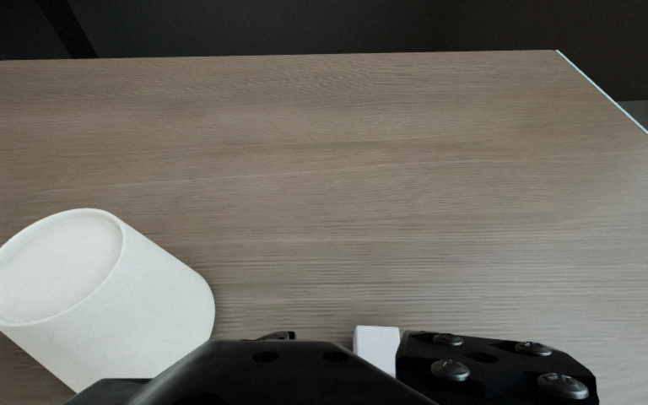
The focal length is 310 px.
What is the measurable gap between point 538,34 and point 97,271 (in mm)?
1362

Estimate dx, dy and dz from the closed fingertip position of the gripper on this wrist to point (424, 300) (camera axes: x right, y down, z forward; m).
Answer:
(0.050, 0.004, 0.059)

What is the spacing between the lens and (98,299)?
10.4cm

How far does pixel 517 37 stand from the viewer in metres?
1.145

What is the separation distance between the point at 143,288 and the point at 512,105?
1.064 ft

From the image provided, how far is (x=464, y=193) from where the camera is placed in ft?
0.733

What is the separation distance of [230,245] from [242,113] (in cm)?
14.2

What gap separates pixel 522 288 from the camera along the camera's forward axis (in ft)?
0.584

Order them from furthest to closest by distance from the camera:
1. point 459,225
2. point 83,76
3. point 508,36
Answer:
point 508,36 → point 83,76 → point 459,225

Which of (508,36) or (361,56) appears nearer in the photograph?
(361,56)

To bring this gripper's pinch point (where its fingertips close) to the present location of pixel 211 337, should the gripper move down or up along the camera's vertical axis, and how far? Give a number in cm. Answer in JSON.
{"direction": "down", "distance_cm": 2.0}

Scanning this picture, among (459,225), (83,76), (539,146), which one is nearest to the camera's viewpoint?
(459,225)

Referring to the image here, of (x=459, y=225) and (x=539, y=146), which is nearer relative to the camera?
(x=459, y=225)

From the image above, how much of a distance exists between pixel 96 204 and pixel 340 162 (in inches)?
6.95

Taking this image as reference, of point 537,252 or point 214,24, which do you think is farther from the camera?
point 214,24

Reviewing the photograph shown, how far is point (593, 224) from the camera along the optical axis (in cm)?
20.6

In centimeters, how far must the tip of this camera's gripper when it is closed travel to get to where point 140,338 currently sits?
7.8

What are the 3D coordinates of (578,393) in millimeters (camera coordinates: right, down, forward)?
(22, 17, 28)

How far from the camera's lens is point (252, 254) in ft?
0.631

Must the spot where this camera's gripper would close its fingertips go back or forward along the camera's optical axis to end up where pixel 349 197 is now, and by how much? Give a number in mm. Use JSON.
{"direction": "forward", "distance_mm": 107}

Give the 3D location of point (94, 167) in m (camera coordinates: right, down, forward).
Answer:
(-0.177, -0.027, 0.242)

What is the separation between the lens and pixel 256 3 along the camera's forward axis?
5.368ft

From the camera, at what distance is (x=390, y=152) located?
25.2cm

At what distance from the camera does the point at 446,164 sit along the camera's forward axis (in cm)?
24.3

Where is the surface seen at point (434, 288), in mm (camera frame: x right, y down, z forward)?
(63, 49, 178)

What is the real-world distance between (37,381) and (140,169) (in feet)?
0.472

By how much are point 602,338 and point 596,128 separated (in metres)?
0.196
